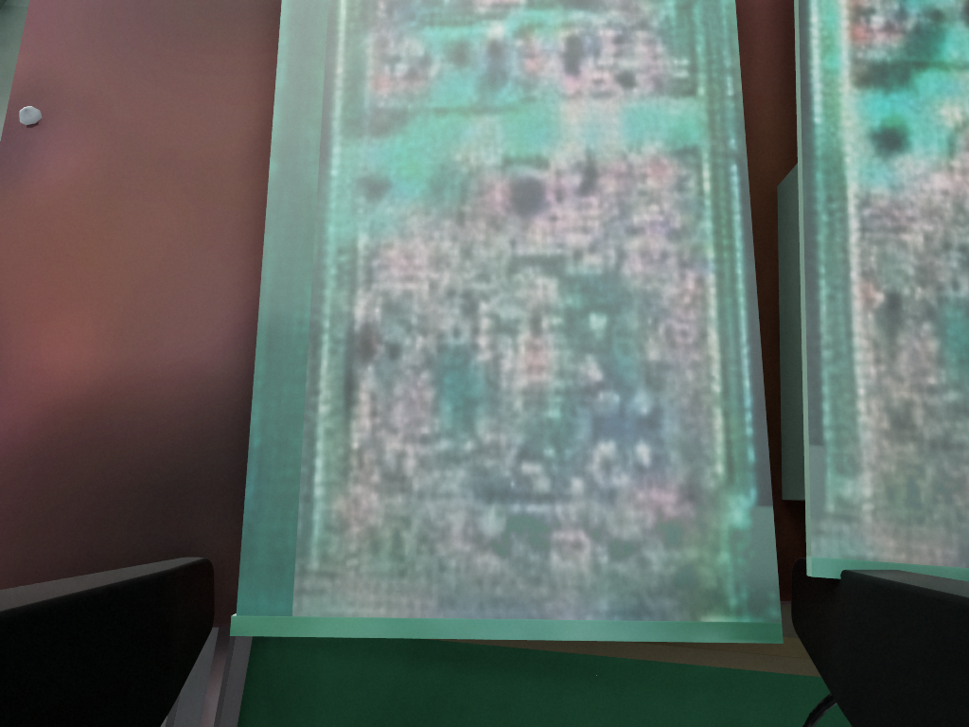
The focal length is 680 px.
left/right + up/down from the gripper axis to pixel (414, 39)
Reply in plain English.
Depth aside, aligning with pixel (414, 39) needs a move of 1.4cm to the left and 8.4cm up.
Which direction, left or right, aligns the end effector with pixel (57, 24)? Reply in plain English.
Pixel (57, 24) lies to the gripper's left.
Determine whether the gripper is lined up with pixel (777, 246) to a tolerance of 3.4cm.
No.
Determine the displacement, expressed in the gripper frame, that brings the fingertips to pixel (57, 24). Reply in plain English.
Measured from the fingertips in the end effector's frame, pixel (57, 24) lies 8.5cm to the left, 10.0cm up and 3.3cm forward.
